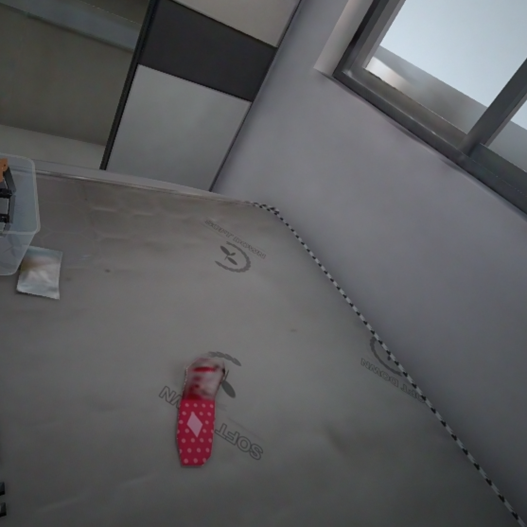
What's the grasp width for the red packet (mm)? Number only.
73
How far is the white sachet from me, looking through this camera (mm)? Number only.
920
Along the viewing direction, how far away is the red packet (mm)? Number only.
880
